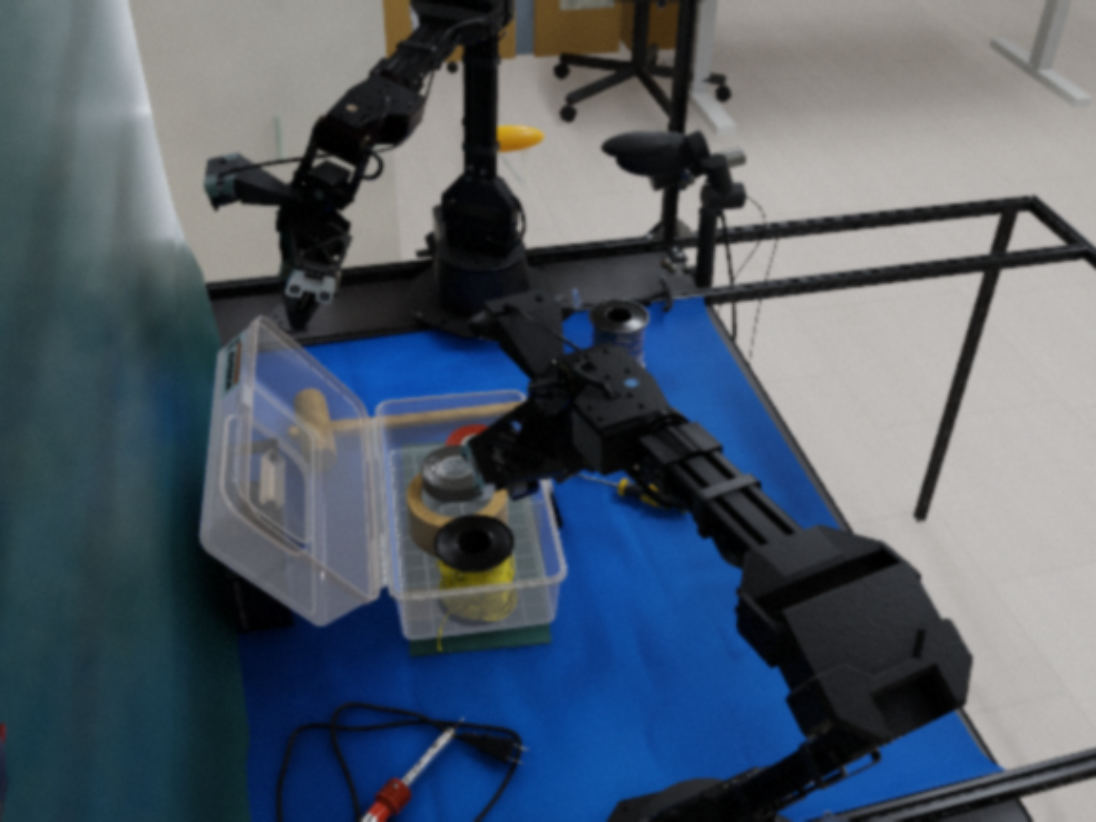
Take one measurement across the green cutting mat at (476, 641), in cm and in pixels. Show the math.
Real span ≈ 14.3 cm
Edges: (409, 650), (549, 633)
Span in pixels = √((549 - 409)² + (650 - 633)²) = 141 px
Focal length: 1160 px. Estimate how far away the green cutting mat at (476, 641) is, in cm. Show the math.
Distance = focal length × real span / span in pixels = 1160 × 14.3 / 141 = 117.6 cm
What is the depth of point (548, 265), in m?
1.776
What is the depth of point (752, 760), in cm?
109.6
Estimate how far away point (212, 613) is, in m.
1.144
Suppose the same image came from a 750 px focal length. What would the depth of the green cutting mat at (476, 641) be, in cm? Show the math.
Distance = focal length × real span / span in pixels = 750 × 14.3 / 141 = 76.1 cm
